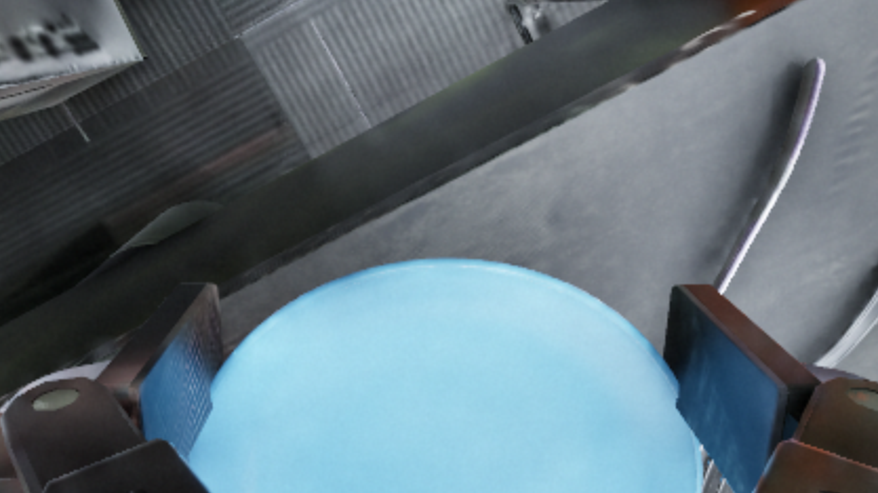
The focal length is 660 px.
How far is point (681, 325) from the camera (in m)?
0.119
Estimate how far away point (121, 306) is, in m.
0.312
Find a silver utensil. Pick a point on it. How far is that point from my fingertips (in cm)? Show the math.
Where the fingertips would meet: at (440, 305), depth ≈ 13.9 cm
Silver utensil: at (805, 97), depth ≈ 18.7 cm
Ahead = object depth − fingertip depth = 18.7 − 13.9 = 4.8 cm
Right of the fingertips ≈ 10.5 cm
Down from the fingertips ≈ -5.2 cm
Distance = √(ahead² + right² + down²) = √(4.8² + 10.5² + (-5.2)²) = 12.7 cm
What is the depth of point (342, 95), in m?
0.939
